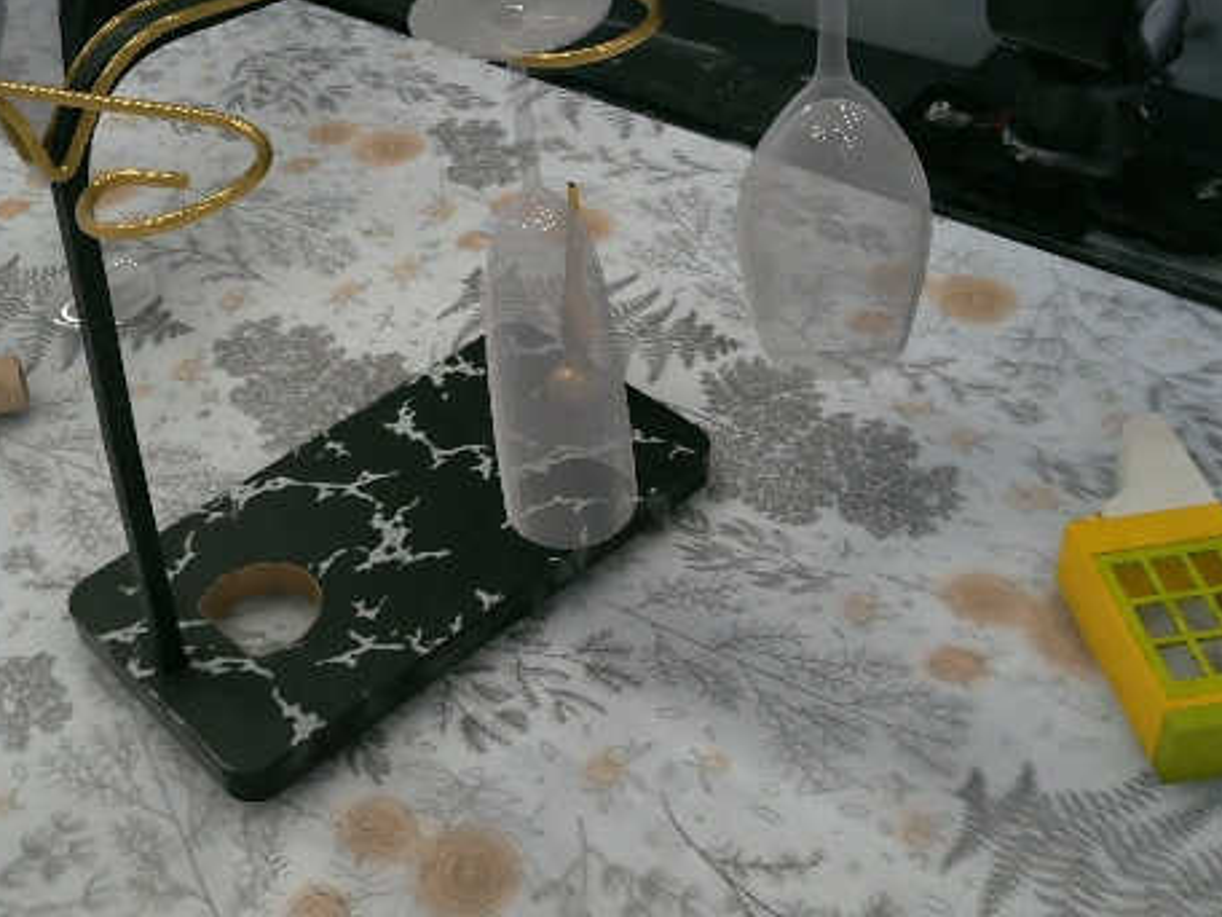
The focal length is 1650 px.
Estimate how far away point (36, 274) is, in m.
0.924
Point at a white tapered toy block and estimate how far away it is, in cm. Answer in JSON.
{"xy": [1153, 465], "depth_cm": 68.1}
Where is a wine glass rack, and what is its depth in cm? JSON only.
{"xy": [448, 569], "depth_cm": 69.2}
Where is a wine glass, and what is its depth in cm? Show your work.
Location: (807, 282)
Opposite edges: (747, 166), (921, 166)
Span in pixels = 921 - 747 = 174 px
Physical span ≈ 6.6 cm
Distance = focal length · physical span / span in pixels = 1650 · 6.6 / 174 = 62.6 cm
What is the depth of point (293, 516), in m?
0.726
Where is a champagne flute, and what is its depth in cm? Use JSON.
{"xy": [550, 266], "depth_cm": 55.1}
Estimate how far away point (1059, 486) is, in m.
0.721
